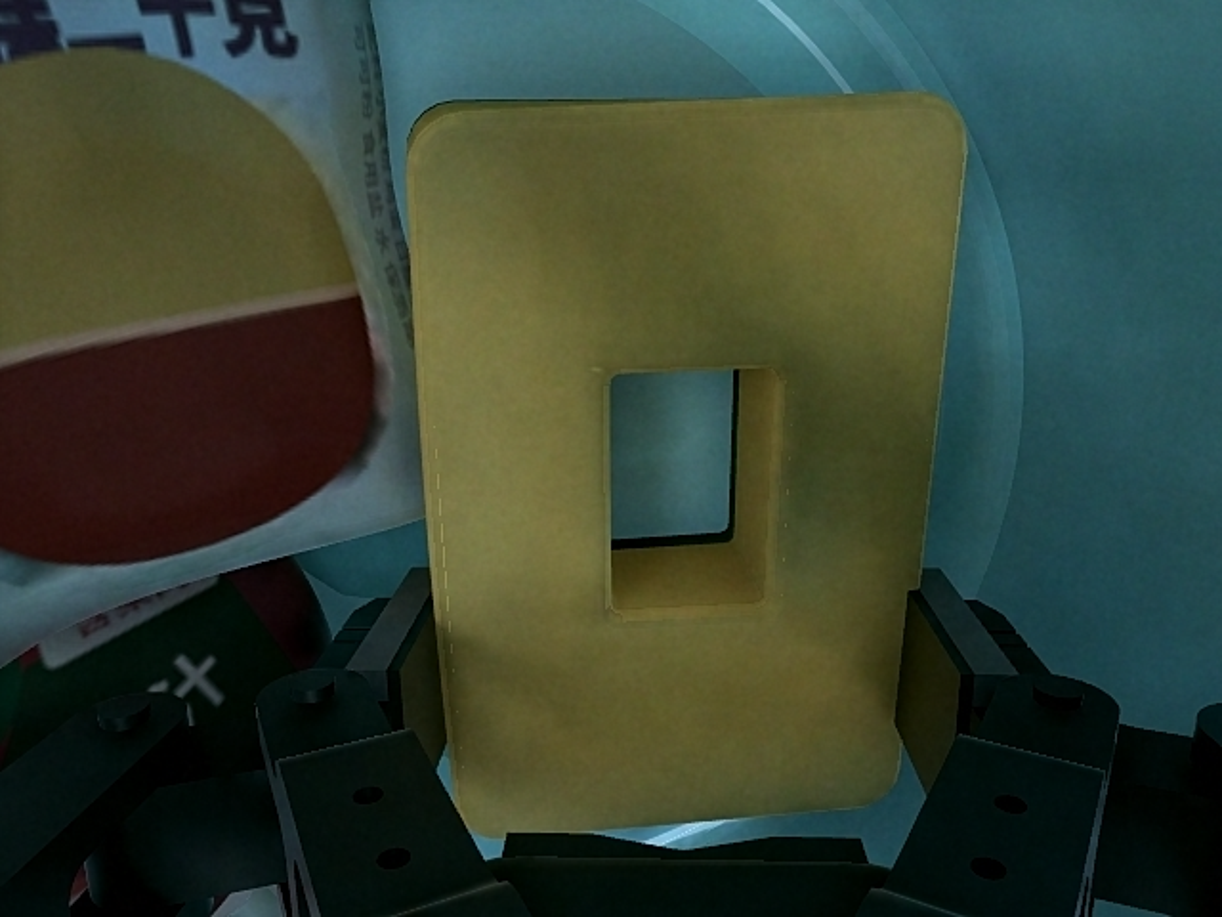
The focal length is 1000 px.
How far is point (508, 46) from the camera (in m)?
0.128
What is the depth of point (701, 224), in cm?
11.5
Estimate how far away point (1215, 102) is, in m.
0.098
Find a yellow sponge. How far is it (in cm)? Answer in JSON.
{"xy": [800, 658], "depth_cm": 14.0}
